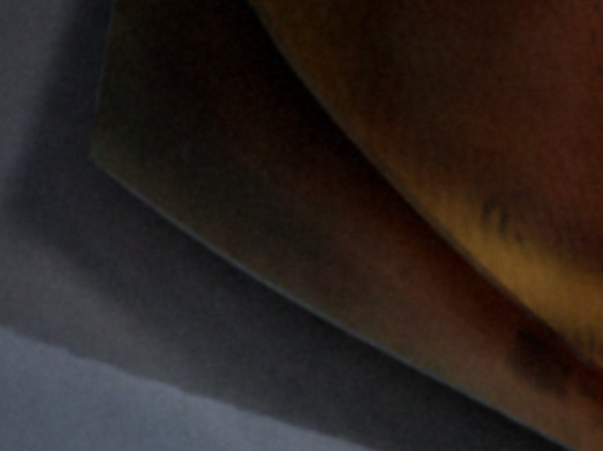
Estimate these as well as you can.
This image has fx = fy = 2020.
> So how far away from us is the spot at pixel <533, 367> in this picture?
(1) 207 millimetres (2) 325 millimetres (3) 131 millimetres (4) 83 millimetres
(3) 131 millimetres
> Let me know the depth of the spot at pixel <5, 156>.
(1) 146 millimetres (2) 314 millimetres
(1) 146 millimetres
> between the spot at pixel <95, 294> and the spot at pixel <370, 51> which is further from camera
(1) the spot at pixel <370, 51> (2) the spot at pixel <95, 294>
(2) the spot at pixel <95, 294>
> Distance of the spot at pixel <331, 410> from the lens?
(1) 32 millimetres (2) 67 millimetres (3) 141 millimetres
(3) 141 millimetres
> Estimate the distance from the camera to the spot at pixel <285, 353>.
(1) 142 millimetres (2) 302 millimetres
(1) 142 millimetres
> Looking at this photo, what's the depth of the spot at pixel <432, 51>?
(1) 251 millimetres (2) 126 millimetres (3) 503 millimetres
(2) 126 millimetres
